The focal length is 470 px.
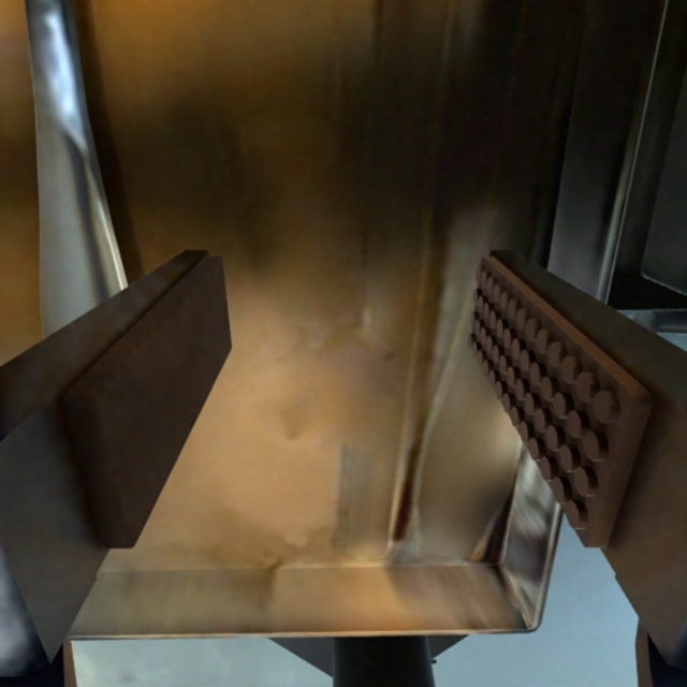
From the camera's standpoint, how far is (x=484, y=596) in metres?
0.149

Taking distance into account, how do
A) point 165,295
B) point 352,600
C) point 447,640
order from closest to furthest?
1. point 165,295
2. point 352,600
3. point 447,640

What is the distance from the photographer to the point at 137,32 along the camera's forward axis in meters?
0.100

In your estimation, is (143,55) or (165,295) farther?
(143,55)

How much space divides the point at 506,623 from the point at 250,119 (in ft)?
0.509

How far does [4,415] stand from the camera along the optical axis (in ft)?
0.130

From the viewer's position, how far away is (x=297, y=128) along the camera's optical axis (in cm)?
10.7

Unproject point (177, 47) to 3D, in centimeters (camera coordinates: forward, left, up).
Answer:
(10.1, 3.6, 6.3)

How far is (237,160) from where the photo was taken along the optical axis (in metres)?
0.110

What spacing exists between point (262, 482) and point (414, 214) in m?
0.091

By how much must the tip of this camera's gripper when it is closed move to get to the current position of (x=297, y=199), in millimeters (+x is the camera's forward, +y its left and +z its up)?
(14, 12, 25)

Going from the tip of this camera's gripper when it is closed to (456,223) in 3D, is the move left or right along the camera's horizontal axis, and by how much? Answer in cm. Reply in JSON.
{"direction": "right", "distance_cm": 2.7}

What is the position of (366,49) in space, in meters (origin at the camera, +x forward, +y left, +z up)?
(0.101, -0.005, 0.063)

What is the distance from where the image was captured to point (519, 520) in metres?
0.145

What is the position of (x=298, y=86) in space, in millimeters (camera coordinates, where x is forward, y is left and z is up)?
(104, 10, 57)

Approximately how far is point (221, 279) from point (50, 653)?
0.063 m

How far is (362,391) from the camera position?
13.3cm

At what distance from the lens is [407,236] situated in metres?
0.117

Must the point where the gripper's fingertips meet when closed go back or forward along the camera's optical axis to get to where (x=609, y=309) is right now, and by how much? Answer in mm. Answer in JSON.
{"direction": "back", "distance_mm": 36}

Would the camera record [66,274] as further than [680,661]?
Yes

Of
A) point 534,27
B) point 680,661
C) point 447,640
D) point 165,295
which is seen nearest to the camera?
point 680,661

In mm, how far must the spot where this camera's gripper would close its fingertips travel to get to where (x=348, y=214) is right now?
27

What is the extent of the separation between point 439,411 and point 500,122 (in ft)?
0.248

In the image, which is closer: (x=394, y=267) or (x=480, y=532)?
(x=394, y=267)

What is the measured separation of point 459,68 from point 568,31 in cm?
2.3

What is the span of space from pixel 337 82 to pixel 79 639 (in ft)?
0.555

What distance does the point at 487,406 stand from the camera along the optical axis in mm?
135
